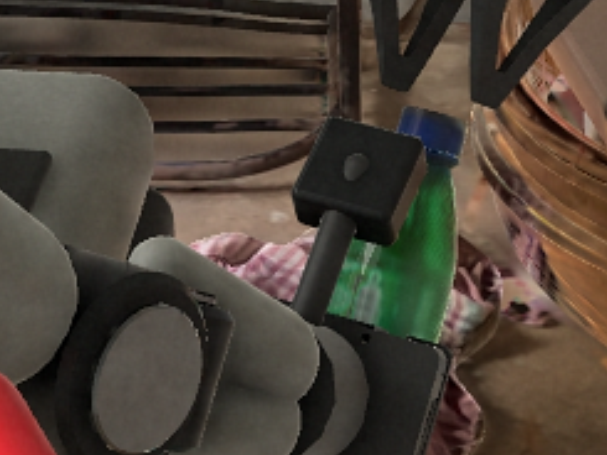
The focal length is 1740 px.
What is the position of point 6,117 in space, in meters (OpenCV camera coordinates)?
(-0.168, -0.062, 0.995)

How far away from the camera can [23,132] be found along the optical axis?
38.58 inches

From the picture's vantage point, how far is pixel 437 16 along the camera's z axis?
789 millimetres

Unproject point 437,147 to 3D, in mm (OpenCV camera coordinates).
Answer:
(58, -35, 748)

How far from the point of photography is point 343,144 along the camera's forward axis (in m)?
0.680

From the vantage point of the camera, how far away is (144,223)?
106.9 cm

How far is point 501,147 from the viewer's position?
1.120 meters

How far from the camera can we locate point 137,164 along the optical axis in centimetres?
100.8

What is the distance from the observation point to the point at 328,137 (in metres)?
0.683

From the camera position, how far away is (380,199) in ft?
2.176

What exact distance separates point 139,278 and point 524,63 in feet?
0.894
